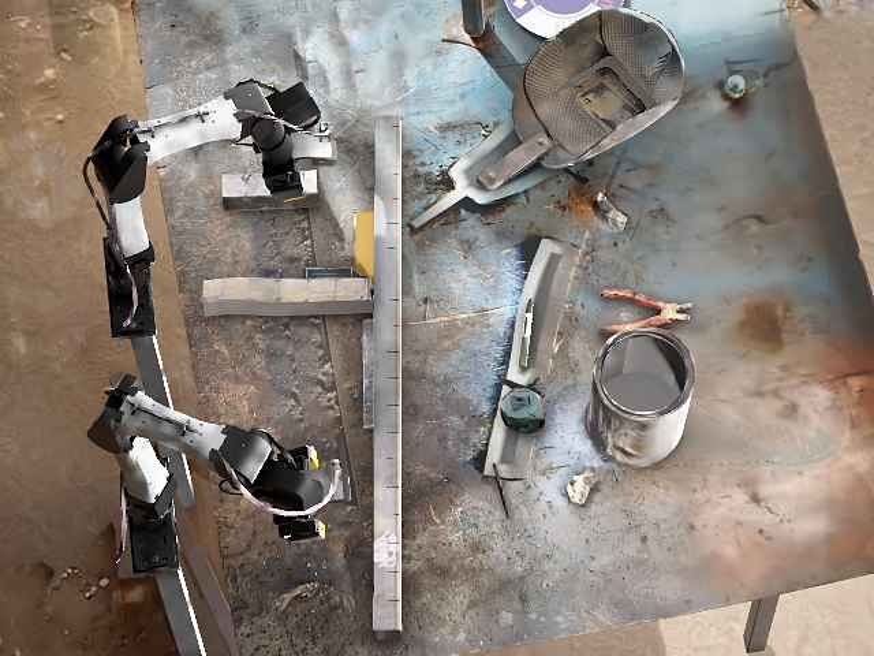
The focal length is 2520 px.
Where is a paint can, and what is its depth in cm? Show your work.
Location: (641, 375)
Edges: (621, 464), (656, 326)
Size in the image = √((656 − 621)² + (464 − 326)²) = 142 px
Actual size ≈ 25.6 cm
Distance from the camera = focal length × actual size ÷ size in the image = 2520 × 25.6 ÷ 142 = 454.3 cm
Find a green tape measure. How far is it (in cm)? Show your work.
Location: (522, 401)
Edges: (522, 388), (522, 433)
Size in the image = 433 − 388 = 45 px
Actual size ≈ 8.1 cm
Distance from the camera = focal length × actual size ÷ size in the image = 2520 × 8.1 ÷ 45 = 453.6 cm
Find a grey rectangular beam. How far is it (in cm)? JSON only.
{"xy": [383, 204], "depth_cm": 461.6}
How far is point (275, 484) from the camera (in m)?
3.922
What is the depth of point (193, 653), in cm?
494.3
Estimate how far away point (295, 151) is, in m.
4.419
